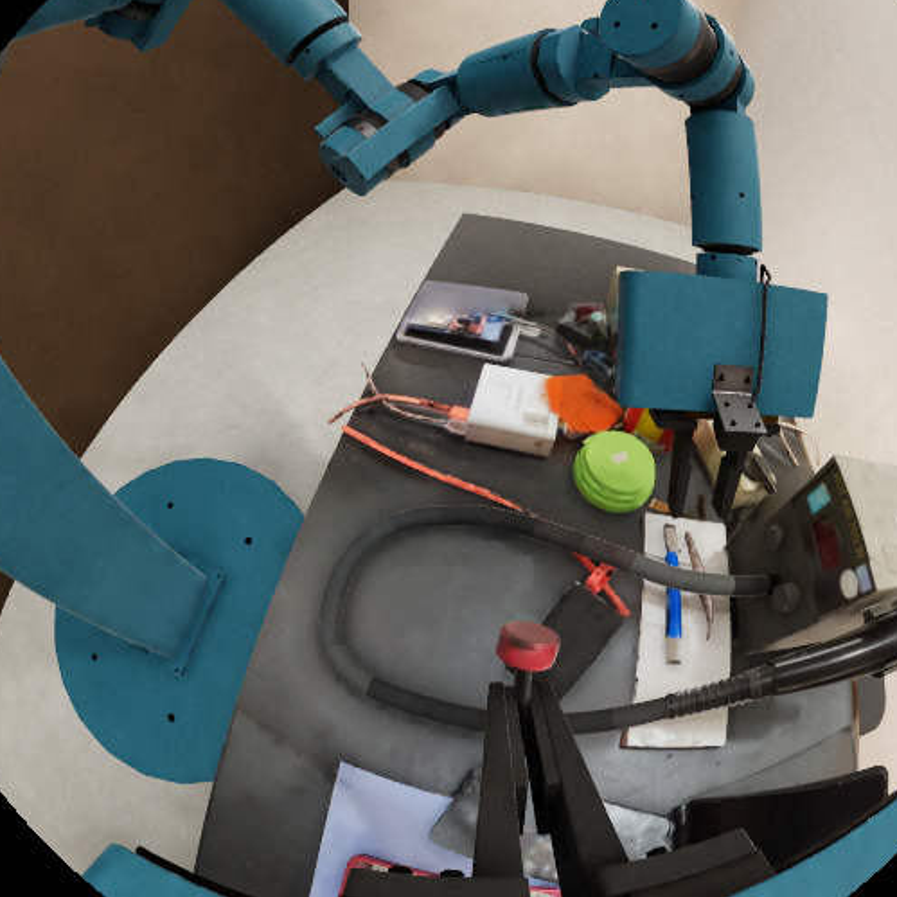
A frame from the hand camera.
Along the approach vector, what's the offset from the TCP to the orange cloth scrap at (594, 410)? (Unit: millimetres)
Roughly 304 millimetres.
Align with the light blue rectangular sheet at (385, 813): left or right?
Left.
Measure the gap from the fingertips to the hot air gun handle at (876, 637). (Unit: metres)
Roughly 0.23 metres.
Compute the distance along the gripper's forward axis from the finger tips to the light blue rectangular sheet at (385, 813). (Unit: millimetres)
Roughly 90 millimetres.
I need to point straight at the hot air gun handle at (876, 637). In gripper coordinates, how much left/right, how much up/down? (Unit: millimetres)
225 millimetres right; 40 millimetres down.
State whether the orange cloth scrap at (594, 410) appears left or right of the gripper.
Right.
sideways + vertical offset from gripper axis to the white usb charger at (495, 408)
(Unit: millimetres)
6 millimetres right; 105 millimetres up.
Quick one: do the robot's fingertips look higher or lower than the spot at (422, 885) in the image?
Higher.
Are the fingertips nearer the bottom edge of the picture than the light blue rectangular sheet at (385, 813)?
No.
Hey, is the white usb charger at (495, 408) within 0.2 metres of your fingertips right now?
No.
